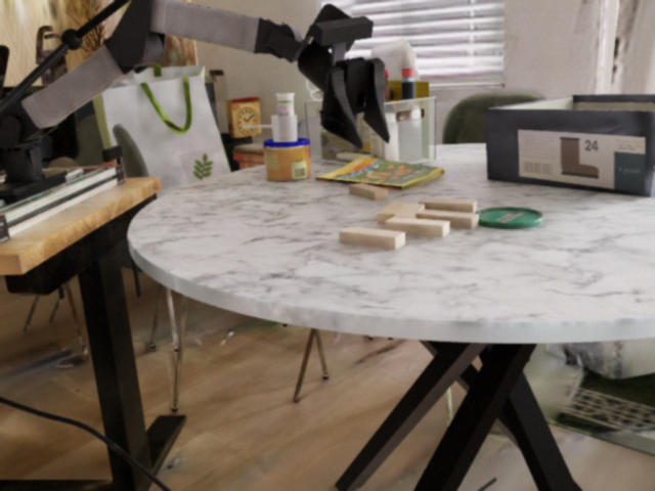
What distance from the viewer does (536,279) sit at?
0.603 meters

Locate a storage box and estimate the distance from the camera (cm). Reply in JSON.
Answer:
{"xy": [550, 136], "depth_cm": 96.8}

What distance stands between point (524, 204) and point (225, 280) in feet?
1.510

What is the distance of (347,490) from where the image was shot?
1.435m

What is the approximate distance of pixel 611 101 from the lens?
1188mm

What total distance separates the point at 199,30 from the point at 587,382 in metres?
1.472

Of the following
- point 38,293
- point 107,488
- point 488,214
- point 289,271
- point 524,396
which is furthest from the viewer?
point 107,488

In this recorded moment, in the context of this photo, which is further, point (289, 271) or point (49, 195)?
point (49, 195)

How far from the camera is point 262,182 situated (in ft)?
3.845

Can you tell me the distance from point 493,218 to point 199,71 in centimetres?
203.1

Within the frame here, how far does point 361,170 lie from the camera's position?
1.163 meters

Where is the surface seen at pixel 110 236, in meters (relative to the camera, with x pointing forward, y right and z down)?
(1.222, -0.417, -0.017)

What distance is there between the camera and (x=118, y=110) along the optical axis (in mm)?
2104

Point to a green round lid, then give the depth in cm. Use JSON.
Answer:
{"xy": [510, 214], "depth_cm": 82.6}

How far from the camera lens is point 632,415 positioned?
1677 mm

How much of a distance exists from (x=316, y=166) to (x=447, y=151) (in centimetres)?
29.9

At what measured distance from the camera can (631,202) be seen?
86.8 cm

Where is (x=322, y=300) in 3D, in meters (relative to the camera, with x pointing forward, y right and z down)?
(0.585, -0.004, 0.050)

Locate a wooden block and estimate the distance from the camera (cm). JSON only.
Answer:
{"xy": [376, 193], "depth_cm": 96.2}
